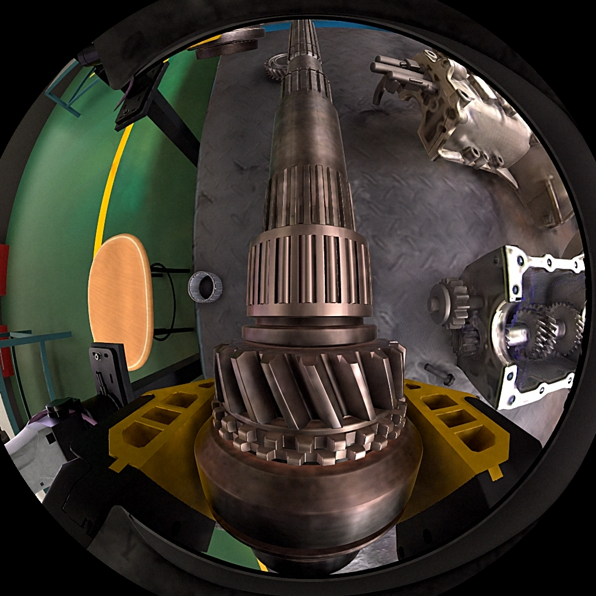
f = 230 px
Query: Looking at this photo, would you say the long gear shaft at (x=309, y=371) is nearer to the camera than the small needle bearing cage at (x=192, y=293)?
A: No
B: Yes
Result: B
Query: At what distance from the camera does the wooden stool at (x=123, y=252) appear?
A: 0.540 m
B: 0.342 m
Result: A
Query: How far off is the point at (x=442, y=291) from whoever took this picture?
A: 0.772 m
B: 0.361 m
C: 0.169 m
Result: C
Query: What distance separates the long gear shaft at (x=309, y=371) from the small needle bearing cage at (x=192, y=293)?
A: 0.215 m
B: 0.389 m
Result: A
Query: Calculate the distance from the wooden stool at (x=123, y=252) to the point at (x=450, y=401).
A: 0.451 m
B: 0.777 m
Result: B
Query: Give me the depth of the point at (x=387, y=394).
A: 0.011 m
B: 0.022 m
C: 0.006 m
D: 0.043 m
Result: D
